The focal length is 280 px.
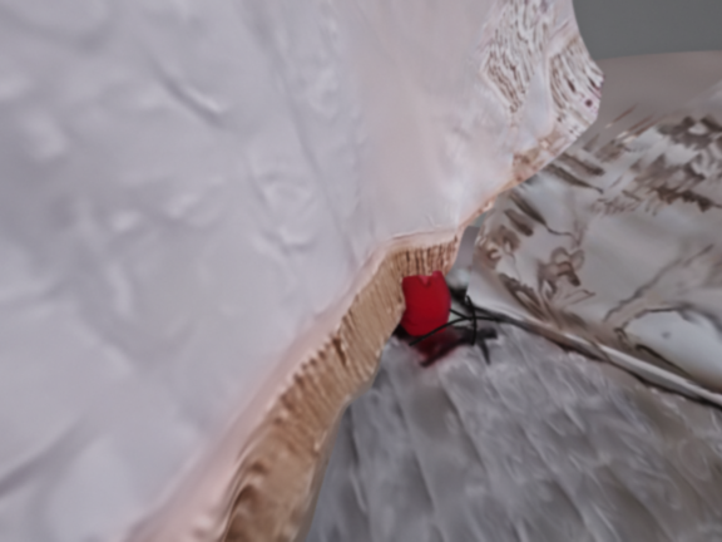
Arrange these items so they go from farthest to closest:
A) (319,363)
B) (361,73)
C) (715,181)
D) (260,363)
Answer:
(715,181) → (361,73) → (319,363) → (260,363)

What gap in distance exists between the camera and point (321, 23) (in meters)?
0.133

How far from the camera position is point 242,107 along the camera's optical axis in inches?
4.27

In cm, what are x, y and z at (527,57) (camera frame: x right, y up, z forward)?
(14.0, 17.7, 21.7)

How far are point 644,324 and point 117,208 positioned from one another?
11.98 inches

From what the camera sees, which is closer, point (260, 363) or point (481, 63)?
point (260, 363)

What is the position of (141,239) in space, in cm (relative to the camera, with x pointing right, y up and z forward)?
(-5.8, 0.9, 8.5)

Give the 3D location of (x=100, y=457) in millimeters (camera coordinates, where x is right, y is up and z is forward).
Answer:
(-59, -43, 74)

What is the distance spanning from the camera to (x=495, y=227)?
0.249 m

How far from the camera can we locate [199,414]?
8.7 centimetres

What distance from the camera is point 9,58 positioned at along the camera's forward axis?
71 mm

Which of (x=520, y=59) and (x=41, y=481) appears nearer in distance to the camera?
(x=41, y=481)

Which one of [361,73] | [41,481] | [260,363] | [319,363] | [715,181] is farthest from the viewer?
[715,181]

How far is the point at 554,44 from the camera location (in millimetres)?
226

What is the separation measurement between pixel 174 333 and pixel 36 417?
2.7 centimetres

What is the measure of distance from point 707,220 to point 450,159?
0.638 ft

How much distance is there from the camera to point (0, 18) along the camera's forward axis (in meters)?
0.071

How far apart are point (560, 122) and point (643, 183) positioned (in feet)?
0.278

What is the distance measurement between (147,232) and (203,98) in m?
0.047

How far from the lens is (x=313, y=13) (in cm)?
12.9

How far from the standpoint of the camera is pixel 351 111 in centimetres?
15.3

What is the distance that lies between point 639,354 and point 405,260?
187mm

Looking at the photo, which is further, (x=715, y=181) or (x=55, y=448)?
(x=715, y=181)
